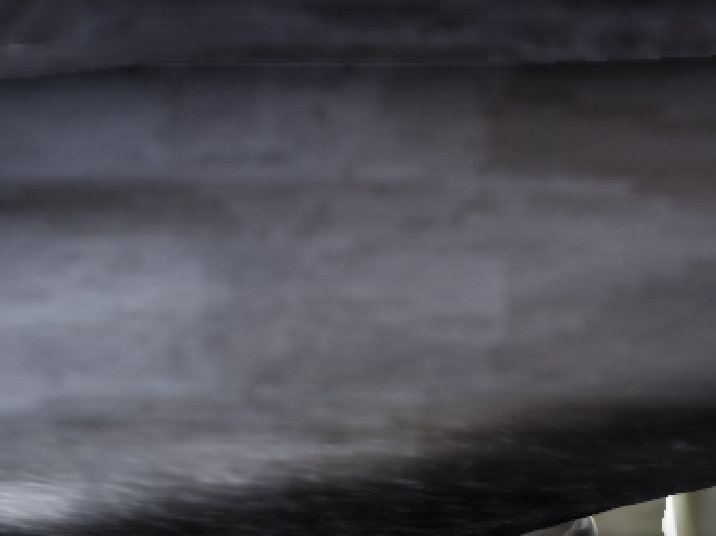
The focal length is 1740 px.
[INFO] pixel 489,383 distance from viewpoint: 2.2 in
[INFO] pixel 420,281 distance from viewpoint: 2.0 in
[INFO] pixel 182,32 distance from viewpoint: 1.7 in
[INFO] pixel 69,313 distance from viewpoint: 2.0 in
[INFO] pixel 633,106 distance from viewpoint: 1.9 in
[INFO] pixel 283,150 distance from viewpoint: 1.9 in
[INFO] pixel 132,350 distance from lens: 2.0 in
